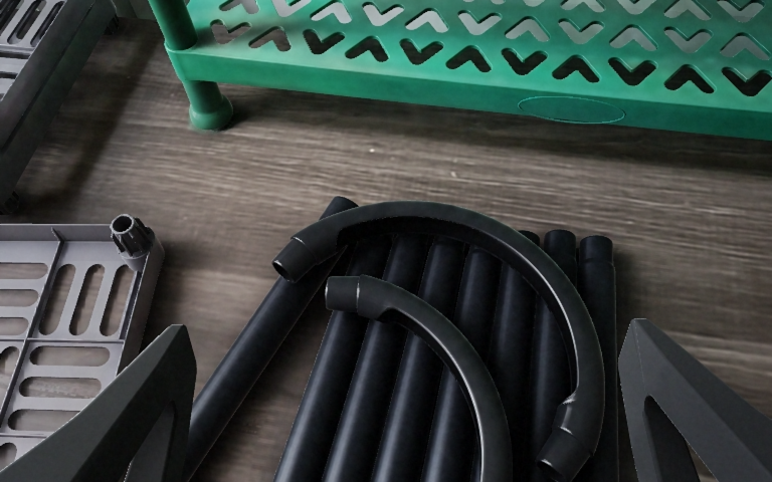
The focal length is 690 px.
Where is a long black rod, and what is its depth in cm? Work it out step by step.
Position in the image: (350, 448)
Endpoints: (345, 398), (386, 411)
Span in pixels = √((386 - 345)² + (411 - 398)²) = 43 px
Real span ≈ 2.3 cm
Distance = focal length × real span / span in pixels = 690 × 2.3 / 43 = 36.9 cm
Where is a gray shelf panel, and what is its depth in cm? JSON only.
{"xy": [53, 47], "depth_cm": 48.5}
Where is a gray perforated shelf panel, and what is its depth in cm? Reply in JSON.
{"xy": [57, 245], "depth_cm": 44.7}
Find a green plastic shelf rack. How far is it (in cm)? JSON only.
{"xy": [386, 81], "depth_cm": 42.3}
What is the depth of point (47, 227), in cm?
43.9
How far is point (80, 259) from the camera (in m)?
0.44
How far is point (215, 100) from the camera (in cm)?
48.2
